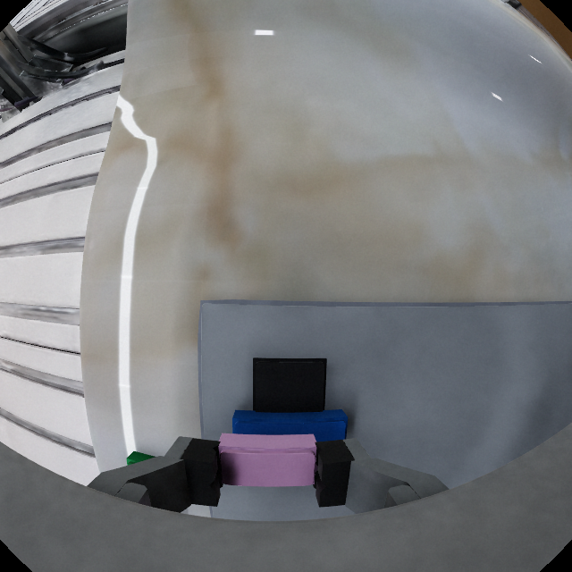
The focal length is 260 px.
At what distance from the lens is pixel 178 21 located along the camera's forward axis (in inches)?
3.79

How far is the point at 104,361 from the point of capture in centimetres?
10.8

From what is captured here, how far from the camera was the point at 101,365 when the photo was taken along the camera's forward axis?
107mm

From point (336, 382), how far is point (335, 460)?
50 millimetres

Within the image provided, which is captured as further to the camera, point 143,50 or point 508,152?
point 508,152

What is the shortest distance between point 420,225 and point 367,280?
0.145 ft

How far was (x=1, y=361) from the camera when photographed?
110 millimetres

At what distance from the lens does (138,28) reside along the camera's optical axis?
0.09 meters

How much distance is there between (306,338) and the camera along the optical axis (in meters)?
0.11

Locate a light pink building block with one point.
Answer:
[272, 463]

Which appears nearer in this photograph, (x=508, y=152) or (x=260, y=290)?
(x=260, y=290)

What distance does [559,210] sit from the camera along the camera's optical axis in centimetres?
14.0

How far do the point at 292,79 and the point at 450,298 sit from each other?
15.5 cm

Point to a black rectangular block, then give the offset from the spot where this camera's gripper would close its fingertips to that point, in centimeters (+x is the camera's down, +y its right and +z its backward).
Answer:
[285, 391], offset (-1.4, 0.6, -2.8)

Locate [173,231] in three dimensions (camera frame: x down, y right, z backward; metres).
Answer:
(-0.026, -0.054, -0.116)

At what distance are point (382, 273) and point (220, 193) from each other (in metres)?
0.09

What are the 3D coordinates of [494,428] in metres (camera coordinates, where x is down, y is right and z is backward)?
(0.092, 0.134, -0.114)

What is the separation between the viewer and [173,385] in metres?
0.11
